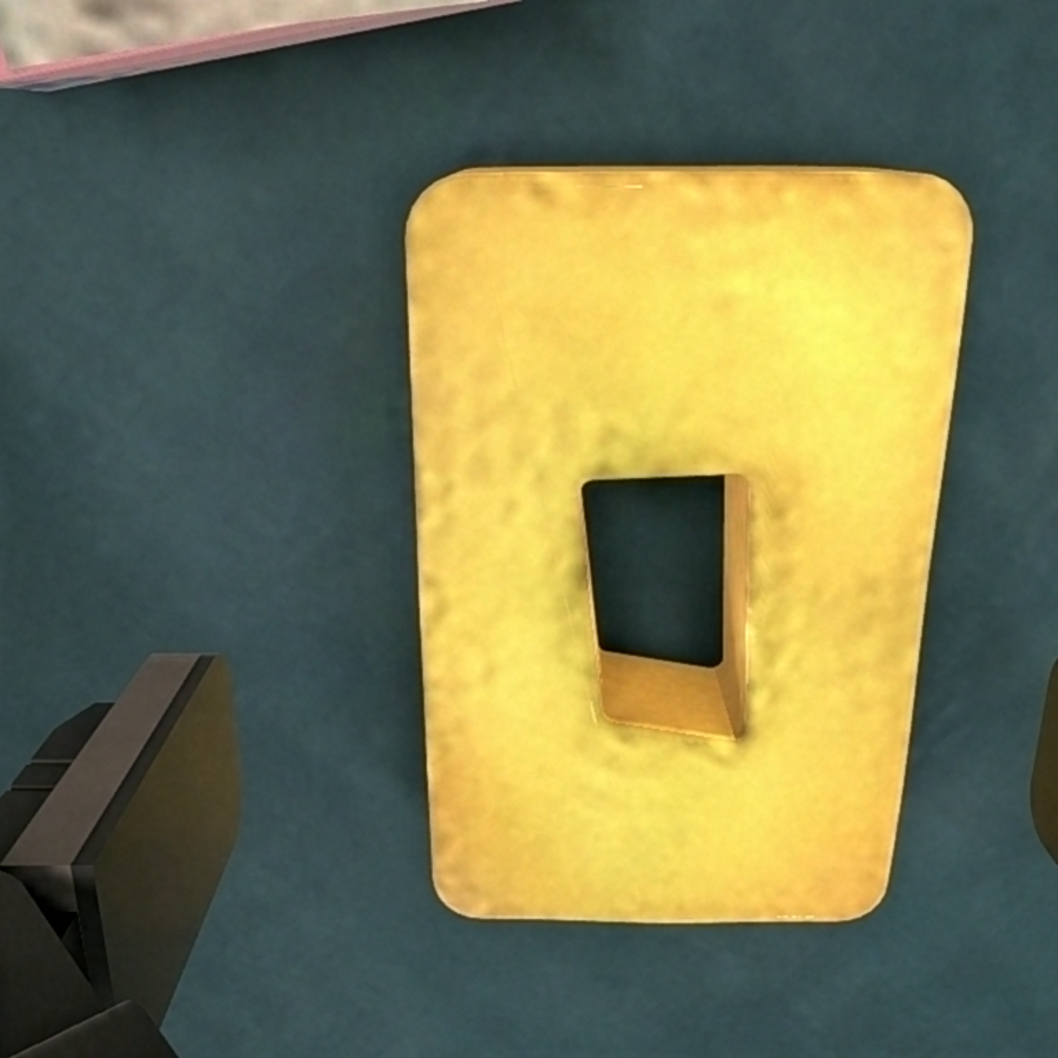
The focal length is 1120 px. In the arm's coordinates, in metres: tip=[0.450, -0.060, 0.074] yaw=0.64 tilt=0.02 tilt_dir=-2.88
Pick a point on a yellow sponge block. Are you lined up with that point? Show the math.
Yellow sponge block: pixel (544, 743)
Spot straight below the gripper: (609, 532)
Offset right in the picture ≈ -0.010 m
Offset up in the picture ≈ -0.024 m
Picture right, in the arm's axes = (cos(yaw), sin(yaw)) = (cos(0.64), sin(0.64)) = (0.802, 0.597)
Picture up, in the arm's axes = (-sin(yaw), cos(yaw)) = (-0.597, 0.802)
Move = offset right × picture right + offset up × picture up = -0.010 × (0.802, 0.597) + (-0.024) × (-0.597, 0.802) = (0.006, -0.025) m
Target = tip + move = (0.450, -0.060) + (0.006, -0.025) = (0.456, -0.085) m
Distance to move = √(0.006² + (-0.025)²) = 0.026 m
Lined up (within 0.02 m)? 0.026 ≥ 0.02, so no
